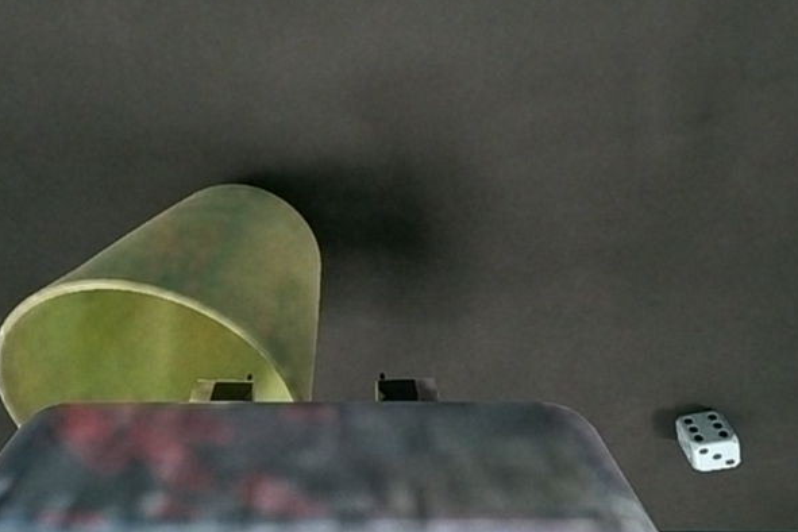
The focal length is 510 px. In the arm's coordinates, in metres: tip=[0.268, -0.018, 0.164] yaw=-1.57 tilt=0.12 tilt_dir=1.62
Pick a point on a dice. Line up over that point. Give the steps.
Dice: at (702, 447)
Going straight down, the gripper lands at: (345, 267)
Gap right in the image ≈ 0.138 m
Gap up in the image ≈ -0.060 m
Image right, in the arm's axes = (cos(yaw), sin(yaw)) = (cos(-1.57), sin(-1.57)) = (0.001, -1.000)
Image up, in the arm's axes = (-sin(yaw), cos(yaw)) = (1.000, 0.001)
Move = gap right · image right + gap up · image up = 0.138 · (0.001, -1.000) + (-0.060) · (1.000, 0.001) = (-0.060, -0.138) m
New position = tip + move = (0.268, -0.018) + (-0.060, -0.138) = (0.208, -0.156) m
Length of the move = √((-0.060)² + (-0.138)²) = 0.150 m
Lined up already (within 0.02 m)? 0.150 ≥ 0.02, so no
